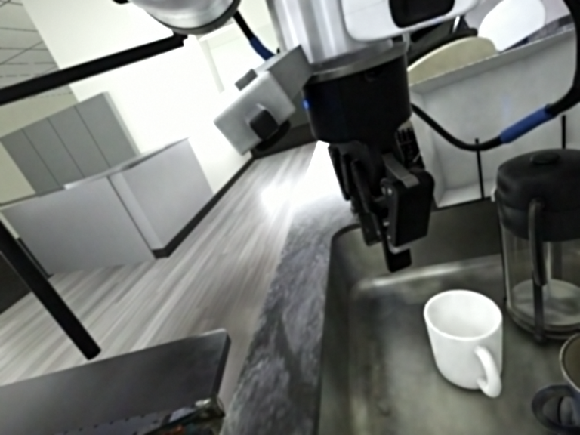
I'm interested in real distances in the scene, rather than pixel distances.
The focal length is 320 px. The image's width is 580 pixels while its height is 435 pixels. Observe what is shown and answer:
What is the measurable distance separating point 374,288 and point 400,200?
41.8 centimetres

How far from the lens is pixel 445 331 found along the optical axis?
0.431 metres

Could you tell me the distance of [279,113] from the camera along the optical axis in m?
0.150

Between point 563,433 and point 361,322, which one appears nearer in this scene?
point 563,433

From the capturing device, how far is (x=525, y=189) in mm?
333

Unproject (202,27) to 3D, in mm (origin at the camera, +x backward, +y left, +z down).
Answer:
(-265, 73, -158)

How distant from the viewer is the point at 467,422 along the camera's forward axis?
35.4 centimetres

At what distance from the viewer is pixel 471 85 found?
43.2 centimetres

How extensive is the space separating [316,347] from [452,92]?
38.2 cm

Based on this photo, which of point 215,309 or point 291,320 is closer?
point 291,320

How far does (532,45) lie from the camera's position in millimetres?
382

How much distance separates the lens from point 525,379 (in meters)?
0.375

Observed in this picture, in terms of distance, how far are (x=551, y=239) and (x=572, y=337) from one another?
0.323 ft

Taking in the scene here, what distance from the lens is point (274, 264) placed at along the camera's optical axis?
7.041 feet

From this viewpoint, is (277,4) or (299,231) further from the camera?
(299,231)

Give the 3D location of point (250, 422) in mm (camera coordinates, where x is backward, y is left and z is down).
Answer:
(-282, 35, 181)

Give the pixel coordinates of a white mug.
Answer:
[467, 359]

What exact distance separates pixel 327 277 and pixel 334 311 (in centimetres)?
4.8
